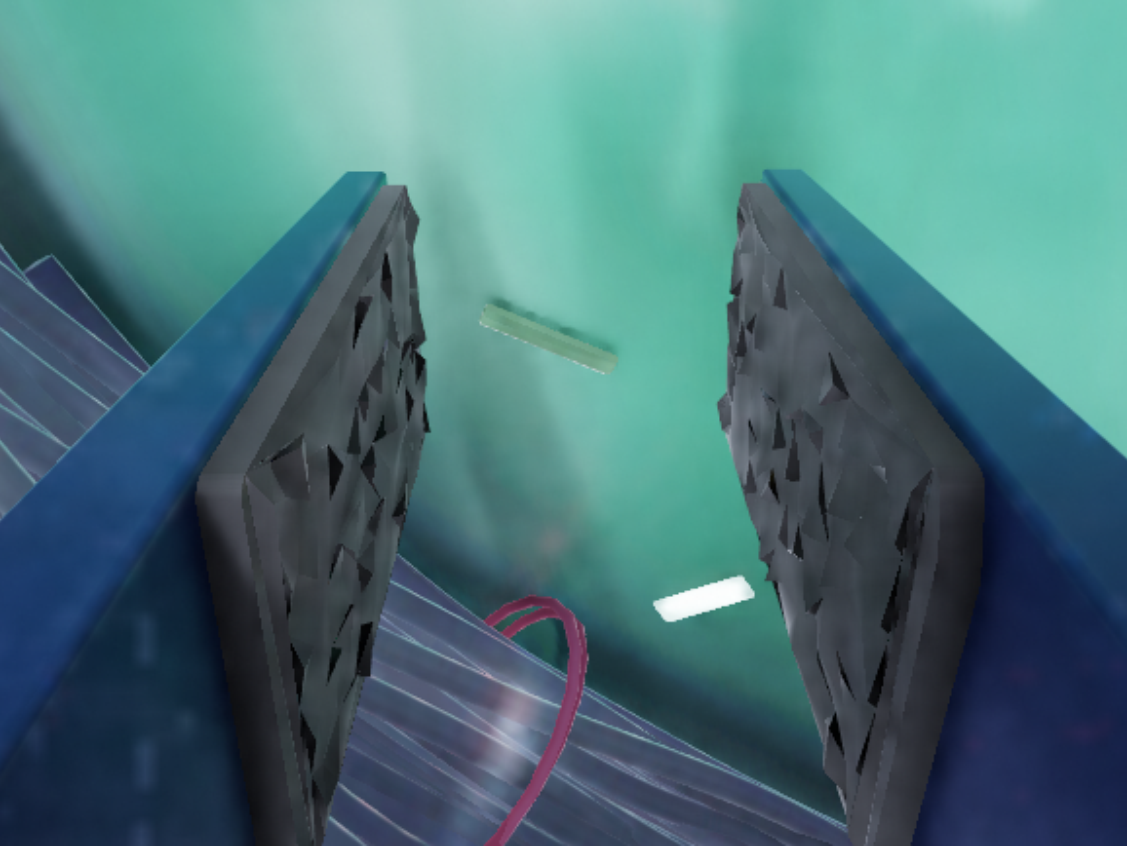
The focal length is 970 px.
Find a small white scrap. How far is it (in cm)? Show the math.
Pixel: (714, 599)
Endpoints: (659, 612), (748, 585)
Span in the image = sqrt((748 - 659)**2 + (612 - 585)**2) = 93 px
Real span ~ 1.3 cm
Distance from the camera = focal length * real span / span in the image = 970 * 1.3 / 93 = 13.6 cm
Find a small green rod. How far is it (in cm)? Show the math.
Pixel: (546, 344)
Endpoints: (481, 312), (614, 366)
Span in the image = sqrt((614 - 481)**2 + (366 - 312)**2) = 144 px
Real span ~ 1.8 cm
Distance from the camera = focal length * real span / span in the image = 970 * 1.8 / 144 = 12.1 cm
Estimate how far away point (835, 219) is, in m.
0.073
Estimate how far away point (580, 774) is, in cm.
13.1
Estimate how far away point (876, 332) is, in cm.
5.5
